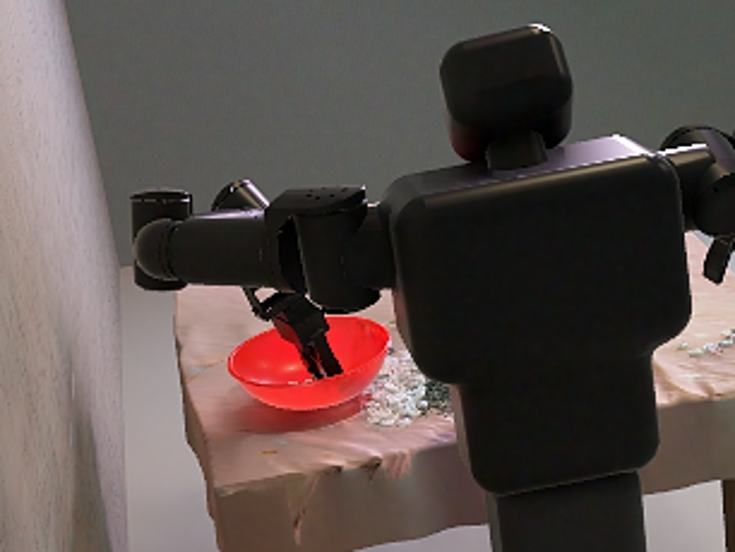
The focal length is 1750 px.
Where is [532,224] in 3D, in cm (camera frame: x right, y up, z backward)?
(18.5, 5.8, -198.3)

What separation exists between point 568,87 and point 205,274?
491mm

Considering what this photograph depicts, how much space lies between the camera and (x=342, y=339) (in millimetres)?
2812

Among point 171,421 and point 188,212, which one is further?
point 171,421

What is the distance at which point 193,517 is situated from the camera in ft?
13.100

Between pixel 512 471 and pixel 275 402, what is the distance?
25.20 inches

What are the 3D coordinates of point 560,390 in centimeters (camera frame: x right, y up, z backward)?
(22.7, -13.4, -206.2)

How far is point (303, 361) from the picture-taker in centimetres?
268.8

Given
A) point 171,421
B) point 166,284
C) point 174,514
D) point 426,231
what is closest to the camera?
point 426,231

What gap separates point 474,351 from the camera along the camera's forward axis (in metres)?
2.011

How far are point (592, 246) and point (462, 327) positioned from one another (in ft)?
0.567

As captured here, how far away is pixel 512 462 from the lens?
2076mm

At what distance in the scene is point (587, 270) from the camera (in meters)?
2.005

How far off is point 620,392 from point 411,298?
0.916ft

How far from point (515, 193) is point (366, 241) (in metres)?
0.181

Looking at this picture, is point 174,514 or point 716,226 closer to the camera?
point 716,226

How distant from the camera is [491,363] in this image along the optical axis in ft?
6.630

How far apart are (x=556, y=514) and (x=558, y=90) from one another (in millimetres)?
508

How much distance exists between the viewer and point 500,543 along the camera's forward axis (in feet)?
7.052

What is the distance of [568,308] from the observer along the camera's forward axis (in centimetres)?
201.3

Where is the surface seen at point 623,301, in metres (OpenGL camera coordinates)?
(0.292, -0.029, -2.019)

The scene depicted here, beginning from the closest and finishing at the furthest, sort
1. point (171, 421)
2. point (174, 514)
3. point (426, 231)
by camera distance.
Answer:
point (426, 231)
point (174, 514)
point (171, 421)

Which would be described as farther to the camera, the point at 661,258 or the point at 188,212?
the point at 188,212
